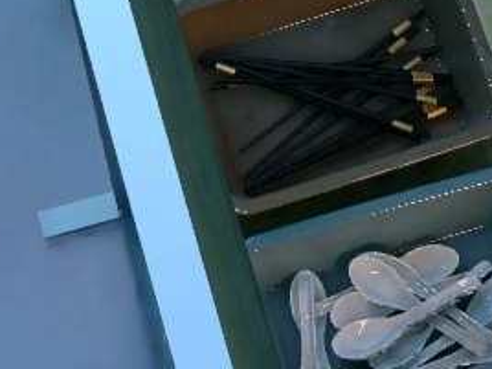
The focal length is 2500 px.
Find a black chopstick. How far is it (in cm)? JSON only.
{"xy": [401, 125], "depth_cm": 251.4}
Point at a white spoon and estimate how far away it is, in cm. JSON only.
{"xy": [404, 270], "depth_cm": 246.4}
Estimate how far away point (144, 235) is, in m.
1.63
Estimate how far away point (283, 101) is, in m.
2.54
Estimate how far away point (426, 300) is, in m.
2.44
